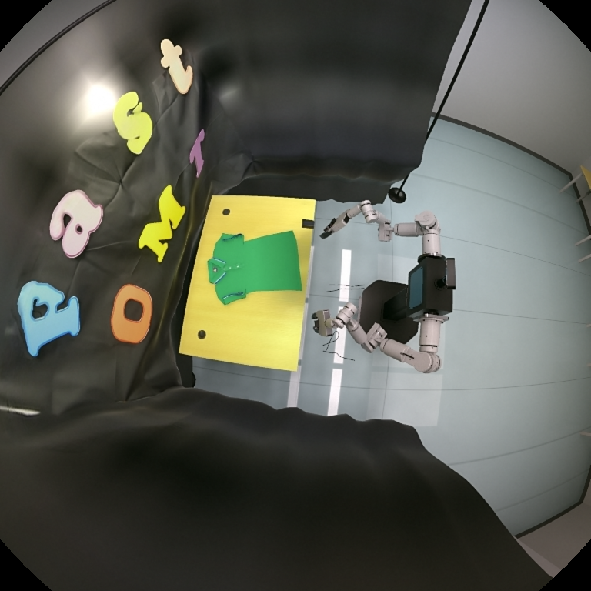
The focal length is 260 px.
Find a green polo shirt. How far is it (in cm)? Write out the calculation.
Location: (275, 256)
Edges: (208, 270), (299, 261)
Span in the image = √((299 − 208)² + (270 − 261)²) = 91 px
Actual span ≈ 61.0 cm
Distance from the camera = focal length × actual span / span in the image = 260 × 61.0 / 91 = 174.3 cm
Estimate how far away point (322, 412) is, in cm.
216.1
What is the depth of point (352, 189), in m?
2.410
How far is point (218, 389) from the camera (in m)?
2.235
